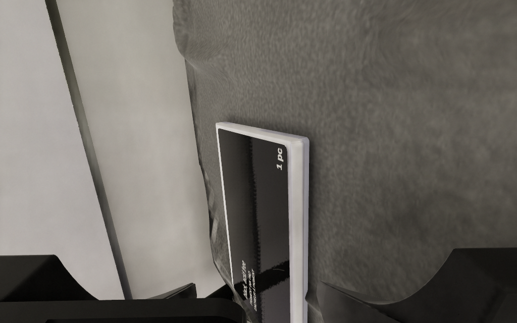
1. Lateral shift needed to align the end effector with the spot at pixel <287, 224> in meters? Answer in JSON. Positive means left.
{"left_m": -0.021}
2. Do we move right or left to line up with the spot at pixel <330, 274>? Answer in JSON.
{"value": "right"}
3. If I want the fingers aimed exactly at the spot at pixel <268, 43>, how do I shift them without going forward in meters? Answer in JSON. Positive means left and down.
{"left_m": -0.010, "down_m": -0.141}
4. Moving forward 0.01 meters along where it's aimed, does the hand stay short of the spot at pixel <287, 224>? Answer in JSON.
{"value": true}
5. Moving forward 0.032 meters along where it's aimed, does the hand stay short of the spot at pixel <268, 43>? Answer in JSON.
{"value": true}
